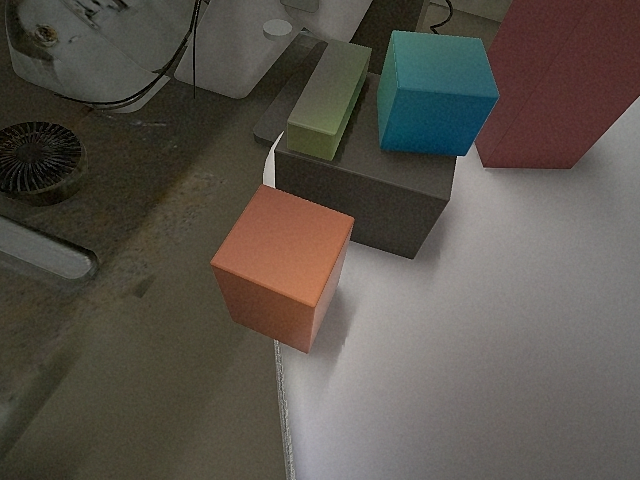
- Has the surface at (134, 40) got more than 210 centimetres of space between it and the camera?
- No.
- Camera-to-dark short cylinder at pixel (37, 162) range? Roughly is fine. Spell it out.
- Eighty-one centimetres.
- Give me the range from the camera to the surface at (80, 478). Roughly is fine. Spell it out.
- Fifty-nine centimetres.
